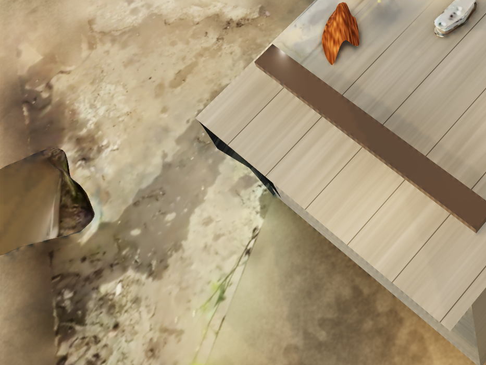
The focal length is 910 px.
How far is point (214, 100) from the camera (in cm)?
204.2
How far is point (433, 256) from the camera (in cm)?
177.1
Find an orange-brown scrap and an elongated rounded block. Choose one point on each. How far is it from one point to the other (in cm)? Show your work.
Orange-brown scrap: pixel (337, 23), depth: about 205.5 cm
Elongated rounded block: pixel (456, 12), depth: about 201.3 cm
Difference in the image plane: about 26.5 cm
Depth difference = 205.5 - 201.3 = 4.2 cm
Distance = sqrt(difference in the image plane^2 + depth difference^2) = sqrt(26.5^2 + 4.2^2) = 26.8 cm
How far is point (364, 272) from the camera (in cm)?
235.5
